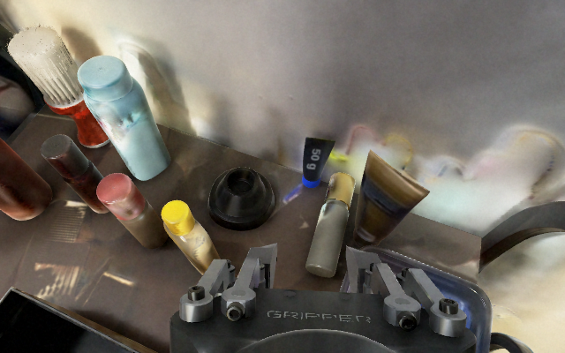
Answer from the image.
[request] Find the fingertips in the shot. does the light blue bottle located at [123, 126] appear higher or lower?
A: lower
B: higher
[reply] B
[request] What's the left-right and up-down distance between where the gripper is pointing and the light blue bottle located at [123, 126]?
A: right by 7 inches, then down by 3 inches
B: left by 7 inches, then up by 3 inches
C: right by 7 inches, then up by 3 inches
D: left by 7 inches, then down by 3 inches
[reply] B
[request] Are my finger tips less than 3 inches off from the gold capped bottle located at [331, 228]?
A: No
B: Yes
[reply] A
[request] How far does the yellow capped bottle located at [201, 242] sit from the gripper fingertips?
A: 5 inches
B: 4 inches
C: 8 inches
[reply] A
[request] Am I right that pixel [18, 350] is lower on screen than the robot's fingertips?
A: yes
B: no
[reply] A
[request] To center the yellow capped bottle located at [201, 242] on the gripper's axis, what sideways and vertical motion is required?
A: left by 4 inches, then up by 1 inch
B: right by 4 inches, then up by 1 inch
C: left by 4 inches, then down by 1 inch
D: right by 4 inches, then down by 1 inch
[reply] C
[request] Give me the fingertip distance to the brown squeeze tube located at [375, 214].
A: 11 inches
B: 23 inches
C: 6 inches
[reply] C
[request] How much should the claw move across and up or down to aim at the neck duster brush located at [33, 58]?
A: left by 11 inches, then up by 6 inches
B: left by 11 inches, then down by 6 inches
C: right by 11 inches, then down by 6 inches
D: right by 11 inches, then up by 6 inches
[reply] A
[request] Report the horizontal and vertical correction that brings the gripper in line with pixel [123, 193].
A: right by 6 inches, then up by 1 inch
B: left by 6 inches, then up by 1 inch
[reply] B
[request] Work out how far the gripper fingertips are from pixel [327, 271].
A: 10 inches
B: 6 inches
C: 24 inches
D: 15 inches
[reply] B
